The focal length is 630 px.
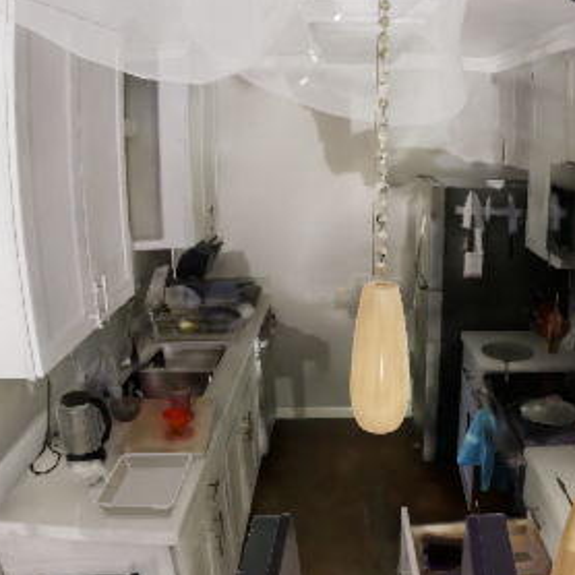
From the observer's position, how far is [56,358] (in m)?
1.69

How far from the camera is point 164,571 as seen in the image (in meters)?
1.72

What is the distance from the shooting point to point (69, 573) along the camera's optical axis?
69.09 inches

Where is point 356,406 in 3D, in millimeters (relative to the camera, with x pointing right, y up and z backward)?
(19, -32, -168)

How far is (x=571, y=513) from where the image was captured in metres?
0.16

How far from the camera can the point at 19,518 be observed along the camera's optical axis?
173.5cm

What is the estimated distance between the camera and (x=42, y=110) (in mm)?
1594

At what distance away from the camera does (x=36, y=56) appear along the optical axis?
1.53 m

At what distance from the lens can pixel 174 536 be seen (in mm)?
1658

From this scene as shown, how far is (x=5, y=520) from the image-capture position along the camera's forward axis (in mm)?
1722
